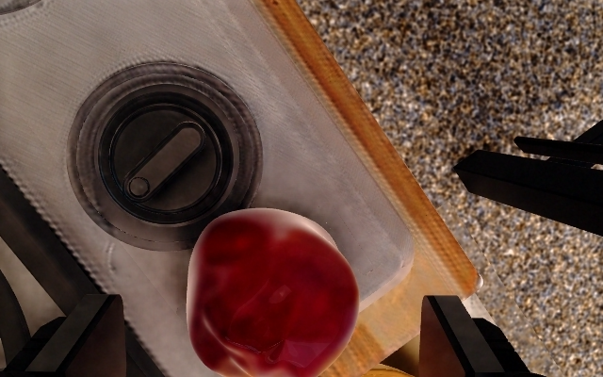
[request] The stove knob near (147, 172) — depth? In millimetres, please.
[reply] ~161 mm
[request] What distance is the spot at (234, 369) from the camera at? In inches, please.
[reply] ~6.5 in
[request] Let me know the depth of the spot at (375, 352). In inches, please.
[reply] ~8.3 in
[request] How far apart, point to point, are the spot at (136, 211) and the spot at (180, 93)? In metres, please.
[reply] ~0.031 m
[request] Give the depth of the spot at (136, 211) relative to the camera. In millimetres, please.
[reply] ~174 mm
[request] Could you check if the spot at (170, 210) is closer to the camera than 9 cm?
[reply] No
